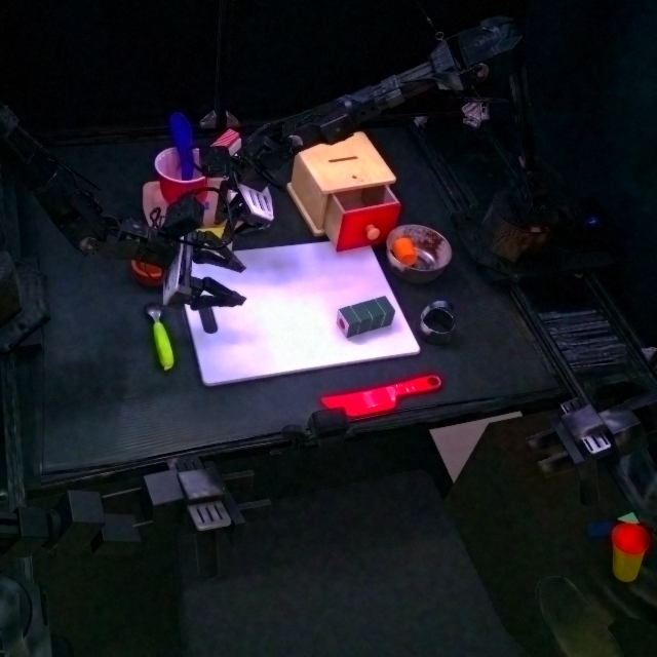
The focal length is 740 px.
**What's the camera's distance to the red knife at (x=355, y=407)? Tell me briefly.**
3.7 feet or so.

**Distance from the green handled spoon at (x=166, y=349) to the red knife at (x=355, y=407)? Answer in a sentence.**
It's about 1.0 feet.

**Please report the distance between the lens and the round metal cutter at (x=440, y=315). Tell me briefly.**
About 4.2 feet from the camera.

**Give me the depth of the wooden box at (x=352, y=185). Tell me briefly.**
Approximately 4.3 feet.

